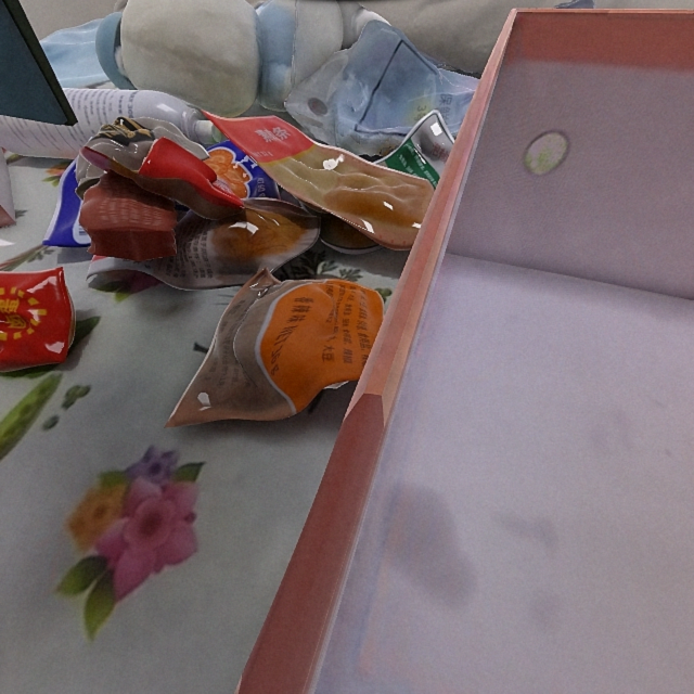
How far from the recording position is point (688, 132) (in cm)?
11.9

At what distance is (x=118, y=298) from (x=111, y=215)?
6.4cm

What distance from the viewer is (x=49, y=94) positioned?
0.083 meters

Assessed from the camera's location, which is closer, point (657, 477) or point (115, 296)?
point (657, 477)

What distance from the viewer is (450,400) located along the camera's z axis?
0.137 meters

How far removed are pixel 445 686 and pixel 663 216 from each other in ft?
0.721

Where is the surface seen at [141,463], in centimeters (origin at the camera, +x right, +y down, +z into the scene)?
(-9.0, 5.1, 12.4)

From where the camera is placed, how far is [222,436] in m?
0.131

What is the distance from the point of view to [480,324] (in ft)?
0.536

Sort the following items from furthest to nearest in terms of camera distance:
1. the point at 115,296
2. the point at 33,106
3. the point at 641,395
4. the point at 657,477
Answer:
the point at 115,296 > the point at 641,395 > the point at 657,477 > the point at 33,106

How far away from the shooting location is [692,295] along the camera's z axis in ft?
0.546

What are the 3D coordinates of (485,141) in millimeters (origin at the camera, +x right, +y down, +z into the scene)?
(71, -105, 145)

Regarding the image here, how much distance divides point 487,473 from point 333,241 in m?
0.162

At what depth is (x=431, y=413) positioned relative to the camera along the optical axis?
0.438 feet

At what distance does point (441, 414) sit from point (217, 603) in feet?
0.365

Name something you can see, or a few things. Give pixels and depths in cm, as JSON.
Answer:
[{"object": "dark red snack packet", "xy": [111, 215], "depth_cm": 13.7}, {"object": "orange snack packet", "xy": [283, 368], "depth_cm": 11.2}, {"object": "red clear packet", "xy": [324, 170], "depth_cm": 20.0}]

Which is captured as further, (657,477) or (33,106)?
(657,477)

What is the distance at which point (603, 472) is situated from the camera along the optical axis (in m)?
0.116
